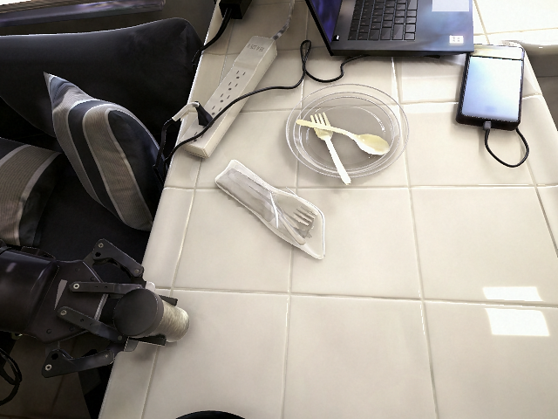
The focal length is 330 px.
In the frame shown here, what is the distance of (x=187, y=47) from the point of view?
38.09 inches

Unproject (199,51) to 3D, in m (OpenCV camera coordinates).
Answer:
(-0.154, -0.304, 0.636)

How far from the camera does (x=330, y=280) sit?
405 mm

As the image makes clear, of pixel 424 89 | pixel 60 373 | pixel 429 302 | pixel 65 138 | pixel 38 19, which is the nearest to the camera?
pixel 60 373

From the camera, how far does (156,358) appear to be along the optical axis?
1.285 feet

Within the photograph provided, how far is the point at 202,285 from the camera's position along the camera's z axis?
0.43 meters

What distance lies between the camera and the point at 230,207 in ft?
1.56

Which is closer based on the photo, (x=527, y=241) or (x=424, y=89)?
(x=527, y=241)

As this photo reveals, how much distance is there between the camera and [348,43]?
0.57 meters

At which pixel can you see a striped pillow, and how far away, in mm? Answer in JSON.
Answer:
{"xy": [91, 133], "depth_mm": 783}

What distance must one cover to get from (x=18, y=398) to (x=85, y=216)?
2.697 feet

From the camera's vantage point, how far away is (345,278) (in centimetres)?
40.3

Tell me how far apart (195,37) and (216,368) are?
94.5cm

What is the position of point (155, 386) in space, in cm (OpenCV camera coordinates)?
(-14.1, 20.2, 37.6)

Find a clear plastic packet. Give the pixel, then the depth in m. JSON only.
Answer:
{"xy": [282, 216], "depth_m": 0.440}

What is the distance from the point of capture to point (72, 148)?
0.87 m

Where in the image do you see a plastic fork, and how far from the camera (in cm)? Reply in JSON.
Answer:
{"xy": [345, 179], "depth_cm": 44.4}

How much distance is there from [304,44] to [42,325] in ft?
1.94

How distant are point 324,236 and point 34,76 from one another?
3.579 ft

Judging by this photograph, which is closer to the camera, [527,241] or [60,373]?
[60,373]
